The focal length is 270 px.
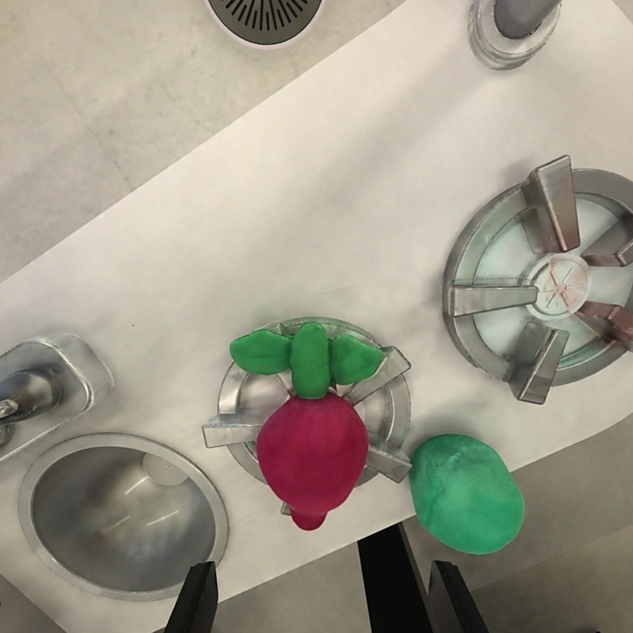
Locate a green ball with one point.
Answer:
(454, 476)

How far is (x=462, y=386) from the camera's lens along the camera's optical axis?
189 mm

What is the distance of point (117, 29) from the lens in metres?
0.511

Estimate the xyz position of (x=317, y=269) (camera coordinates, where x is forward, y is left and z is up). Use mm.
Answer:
(172, -1, 29)

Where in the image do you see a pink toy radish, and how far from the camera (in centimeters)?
(325,458), 12.6 centimeters

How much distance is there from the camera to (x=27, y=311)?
0.574ft

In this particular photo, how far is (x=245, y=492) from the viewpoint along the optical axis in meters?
0.204

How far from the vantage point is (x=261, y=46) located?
52.0 cm

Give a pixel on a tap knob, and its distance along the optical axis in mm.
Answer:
[13,390], 143 mm

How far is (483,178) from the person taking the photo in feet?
0.535

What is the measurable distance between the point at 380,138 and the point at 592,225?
13.7 cm

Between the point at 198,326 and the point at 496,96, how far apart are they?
0.726 ft

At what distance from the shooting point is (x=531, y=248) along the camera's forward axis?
0.545 ft

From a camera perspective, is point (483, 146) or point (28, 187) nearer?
point (483, 146)

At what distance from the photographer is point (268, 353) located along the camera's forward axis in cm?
14.9

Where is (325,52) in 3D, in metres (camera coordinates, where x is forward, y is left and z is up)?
(0.524, -0.015, 0.493)

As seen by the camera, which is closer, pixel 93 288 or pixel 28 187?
pixel 93 288

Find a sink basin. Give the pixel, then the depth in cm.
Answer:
(134, 516), 26.0 cm

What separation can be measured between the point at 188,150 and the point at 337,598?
1.256m

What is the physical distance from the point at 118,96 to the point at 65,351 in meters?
0.618
